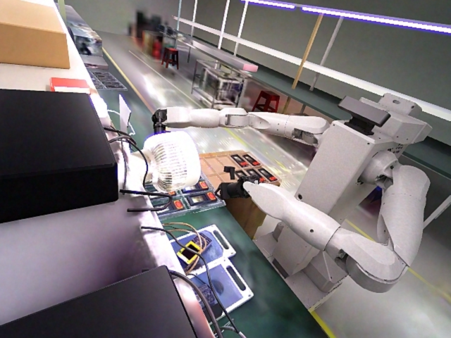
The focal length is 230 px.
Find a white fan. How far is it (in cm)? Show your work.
Location: (178, 162)
Edge pixels: (166, 133), (175, 190)
Apparent size = sqrt((175 - 166)**2 + (190 - 133)**2) = 58 px
Real size ~ 14.4 cm
Depth = focal length * real size / apparent size = 230 * 14.4 / 58 = 57.1 cm
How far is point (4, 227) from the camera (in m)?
0.264
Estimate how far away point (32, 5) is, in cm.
104.0
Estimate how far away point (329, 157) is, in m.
0.952
